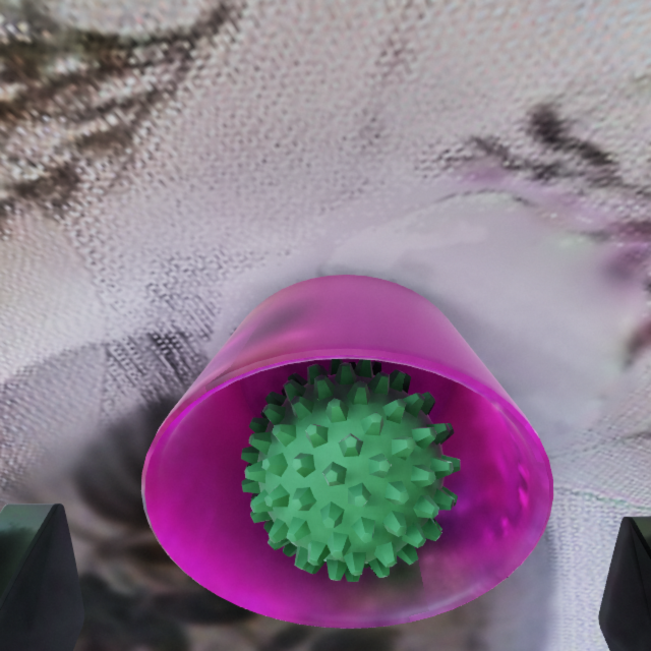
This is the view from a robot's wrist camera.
the spot at pixel <20, 475> depth along approach from the jaw tips: 35 mm.
fingertips to the spot at pixel <492, 169> along approach axis: 17 mm.
the spot at pixel <263, 583> side relative to gripper (left/right): Left.
the spot at pixel <492, 169> in-plane gripper correction: 22 mm to the right, 51 mm up.
end effector lateral offset to the spot at pixel <20, 475>: 66 mm to the left.
Hand cam up/down from the gripper's centerline for the spot at pixel <263, 583>: Down.
the spot at pixel <263, 583> camera range: 115 mm.
